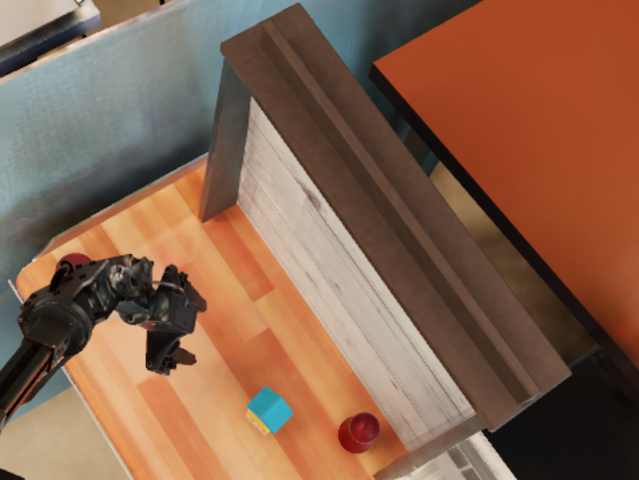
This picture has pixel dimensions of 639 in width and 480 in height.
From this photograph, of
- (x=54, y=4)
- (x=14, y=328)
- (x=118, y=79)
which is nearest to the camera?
(x=54, y=4)

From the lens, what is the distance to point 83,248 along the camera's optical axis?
1070 mm

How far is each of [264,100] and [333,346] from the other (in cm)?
39.3

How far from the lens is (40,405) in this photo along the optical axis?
1.538 metres

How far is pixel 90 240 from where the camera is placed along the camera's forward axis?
3.522ft

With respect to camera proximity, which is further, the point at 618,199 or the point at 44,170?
the point at 44,170

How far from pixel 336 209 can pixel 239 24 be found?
1.349 ft

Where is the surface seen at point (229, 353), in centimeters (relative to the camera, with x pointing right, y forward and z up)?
(-9.5, 105.3, -12.0)

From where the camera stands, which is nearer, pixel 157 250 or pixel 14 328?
pixel 157 250

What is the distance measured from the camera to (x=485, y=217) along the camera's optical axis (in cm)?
172.8

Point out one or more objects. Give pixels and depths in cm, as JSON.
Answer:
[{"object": "blue roof block", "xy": [272, 405], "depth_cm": 97.9}]

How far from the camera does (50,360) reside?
0.743 m

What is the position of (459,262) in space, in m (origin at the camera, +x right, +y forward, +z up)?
(0.102, 0.726, -0.017)

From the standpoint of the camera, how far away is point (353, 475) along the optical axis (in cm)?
102.9

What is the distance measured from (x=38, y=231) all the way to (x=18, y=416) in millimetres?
478

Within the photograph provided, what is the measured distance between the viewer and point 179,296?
0.897 metres

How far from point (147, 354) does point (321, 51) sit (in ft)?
1.107

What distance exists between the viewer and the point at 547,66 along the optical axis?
1009 mm
